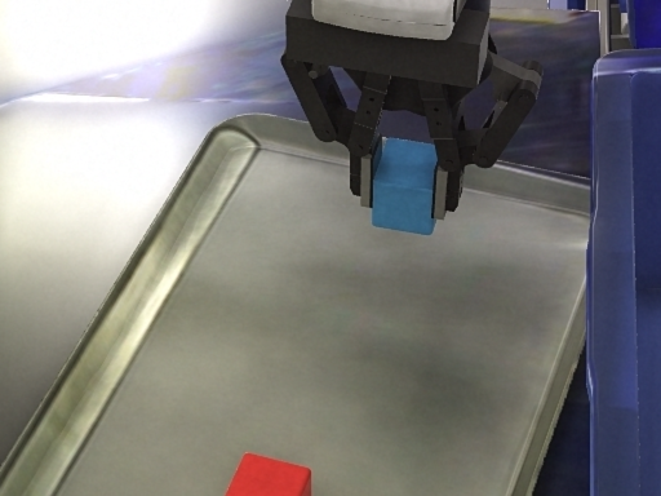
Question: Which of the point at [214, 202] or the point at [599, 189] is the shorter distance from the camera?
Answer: point at [599, 189]

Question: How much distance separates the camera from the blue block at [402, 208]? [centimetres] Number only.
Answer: 99.9

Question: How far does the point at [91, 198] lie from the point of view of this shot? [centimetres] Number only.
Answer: 112.5

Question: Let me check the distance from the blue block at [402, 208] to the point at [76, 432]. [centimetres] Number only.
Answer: 21.1

